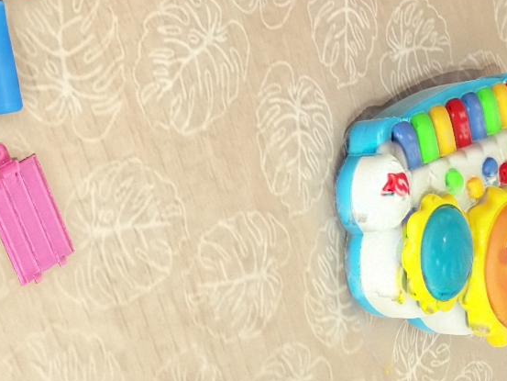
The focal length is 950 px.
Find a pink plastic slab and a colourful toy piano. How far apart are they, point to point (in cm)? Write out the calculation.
Pink plastic slab: pixel (39, 229), depth ≈ 46.8 cm
Colourful toy piano: pixel (424, 248), depth ≈ 60.0 cm
Difference in the image plane ≈ 23.1 cm
Depth difference = 60.0 - 46.8 = 13.2 cm
Total distance = √(difference in the image plane² + depth difference²) = √(23.1² + 13.2²) = 26.6 cm
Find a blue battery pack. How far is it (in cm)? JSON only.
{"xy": [5, 104], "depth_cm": 43.7}
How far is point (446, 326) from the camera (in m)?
0.672
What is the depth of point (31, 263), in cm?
46.5
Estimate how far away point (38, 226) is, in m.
0.467
